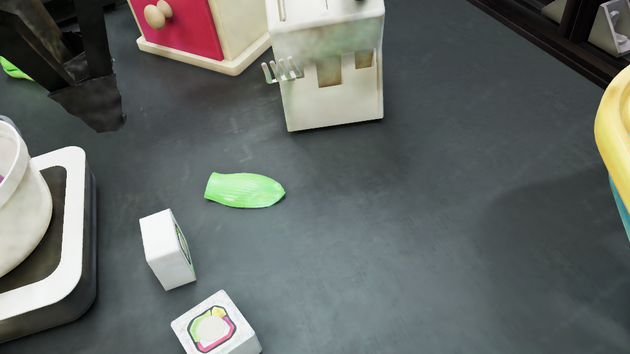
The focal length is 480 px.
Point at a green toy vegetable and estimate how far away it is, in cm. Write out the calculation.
Pixel: (253, 189)
Opposite edges: (206, 189), (285, 191)
Size in pixels = √((285 − 206)² + (191 − 189)²) = 79 px
Actual size ≈ 6.0 cm
Depth = focal length × actual size ÷ size in pixels = 480 × 6.0 ÷ 79 = 36.5 cm
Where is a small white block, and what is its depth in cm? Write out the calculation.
Pixel: (167, 268)
Opposite edges: (153, 214), (179, 286)
Size in pixels = √((179 − 153)² + (286 − 214)²) = 77 px
Actual size ≈ 5.0 cm
Depth = focal length × actual size ÷ size in pixels = 480 × 5.0 ÷ 77 = 31.2 cm
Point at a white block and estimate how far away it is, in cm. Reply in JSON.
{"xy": [219, 328], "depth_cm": 26.6}
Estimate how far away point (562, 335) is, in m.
0.25
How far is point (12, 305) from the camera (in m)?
0.29
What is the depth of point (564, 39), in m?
0.36
